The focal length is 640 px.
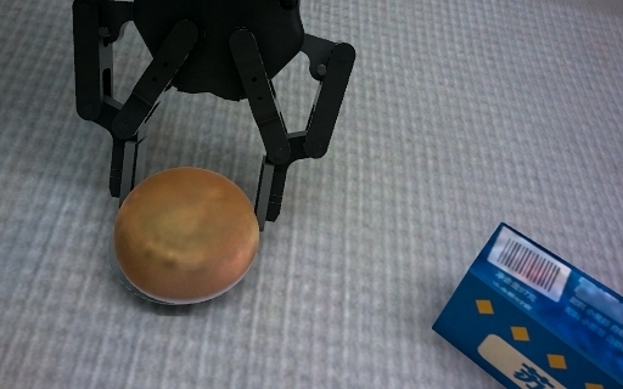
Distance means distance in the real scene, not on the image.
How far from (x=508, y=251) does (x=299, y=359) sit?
11.6 cm

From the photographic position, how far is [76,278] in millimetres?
327

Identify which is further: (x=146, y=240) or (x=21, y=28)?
(x=21, y=28)

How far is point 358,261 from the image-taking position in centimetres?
36.3

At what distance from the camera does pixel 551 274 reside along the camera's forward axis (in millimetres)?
309

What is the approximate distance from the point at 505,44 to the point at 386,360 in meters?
0.31

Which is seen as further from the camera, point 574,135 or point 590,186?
point 574,135

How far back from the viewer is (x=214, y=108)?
0.42 metres

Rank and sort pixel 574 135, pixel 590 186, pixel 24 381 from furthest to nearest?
1. pixel 574 135
2. pixel 590 186
3. pixel 24 381

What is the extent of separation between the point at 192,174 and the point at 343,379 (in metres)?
0.13

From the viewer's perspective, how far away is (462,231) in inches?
15.39

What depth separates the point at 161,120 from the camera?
15.94 inches

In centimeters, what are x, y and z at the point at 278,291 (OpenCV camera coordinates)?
(-1.8, 5.2, 34.3)

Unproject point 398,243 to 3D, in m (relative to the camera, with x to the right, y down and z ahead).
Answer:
(0.051, 0.029, 0.377)

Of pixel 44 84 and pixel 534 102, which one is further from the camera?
pixel 534 102

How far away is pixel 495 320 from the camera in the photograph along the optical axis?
30.8 cm

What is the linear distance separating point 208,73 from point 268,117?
3.6 cm

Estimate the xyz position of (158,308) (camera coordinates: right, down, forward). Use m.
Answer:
(-0.078, 0.058, 0.324)

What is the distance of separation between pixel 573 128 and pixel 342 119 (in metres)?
0.18

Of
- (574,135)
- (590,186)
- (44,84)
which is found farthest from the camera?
(574,135)

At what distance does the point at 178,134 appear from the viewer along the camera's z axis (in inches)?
15.76

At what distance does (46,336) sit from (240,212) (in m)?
0.11

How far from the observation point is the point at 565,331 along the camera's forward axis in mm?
290
